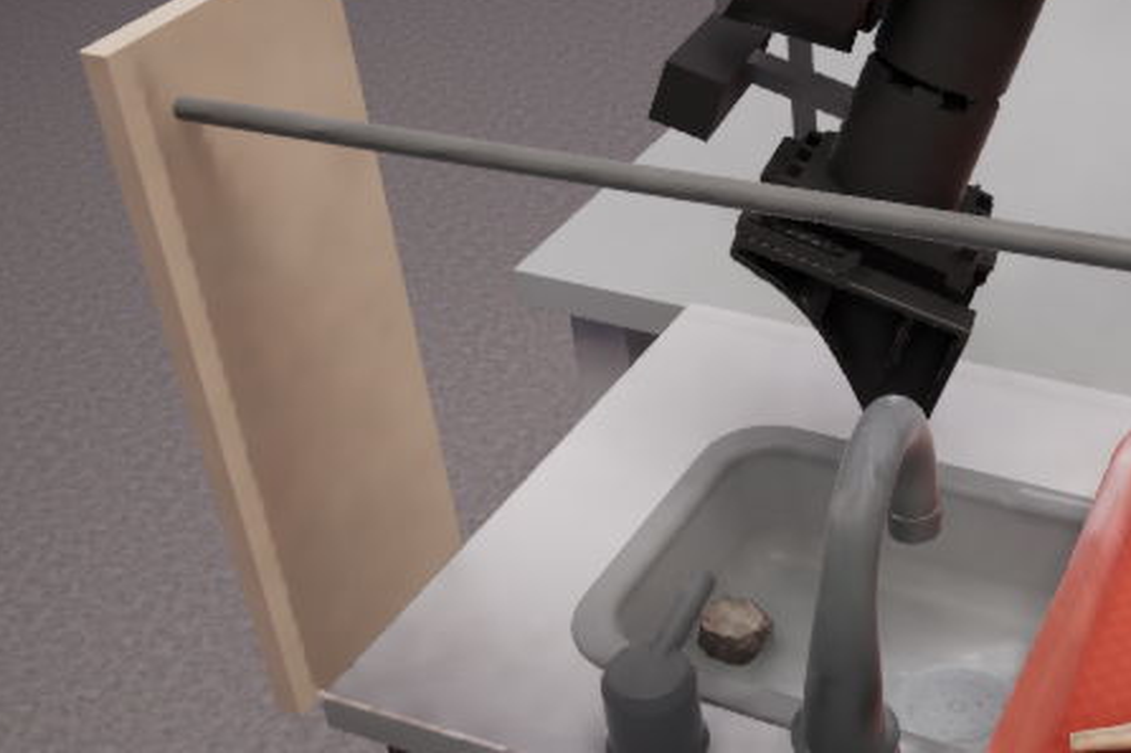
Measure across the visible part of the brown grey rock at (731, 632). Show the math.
Physical size: about 3.0 cm
Edges: (718, 658), (747, 601)
Size in pixels = sqrt((747 - 718)^2 + (658 - 601)^2) = 64 px
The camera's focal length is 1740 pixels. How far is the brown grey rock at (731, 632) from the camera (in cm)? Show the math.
Depth = focal length * physical size / size in pixels = 1740 * 3.0 / 64 = 81.6 cm
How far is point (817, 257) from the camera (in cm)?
67.9
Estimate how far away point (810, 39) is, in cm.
66.1
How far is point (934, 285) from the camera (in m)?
0.758
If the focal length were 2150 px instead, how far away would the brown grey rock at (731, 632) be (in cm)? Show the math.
Depth = focal length * physical size / size in pixels = 2150 * 3.0 / 64 = 100.8 cm
